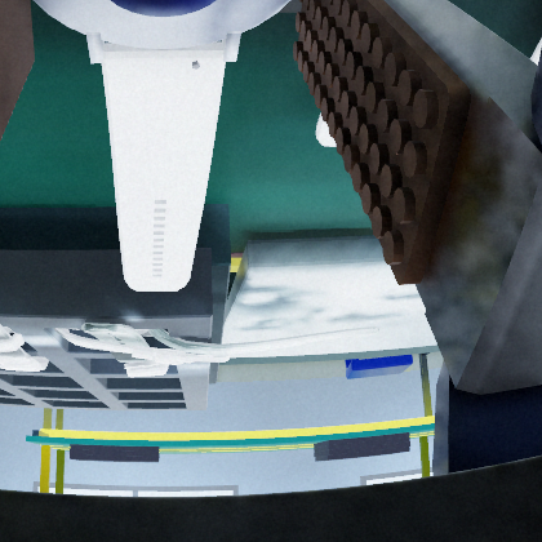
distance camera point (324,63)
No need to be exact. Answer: 8 cm
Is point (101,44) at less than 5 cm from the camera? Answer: nope
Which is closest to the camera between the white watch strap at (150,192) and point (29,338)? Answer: the white watch strap at (150,192)
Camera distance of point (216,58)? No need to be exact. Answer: 10 cm
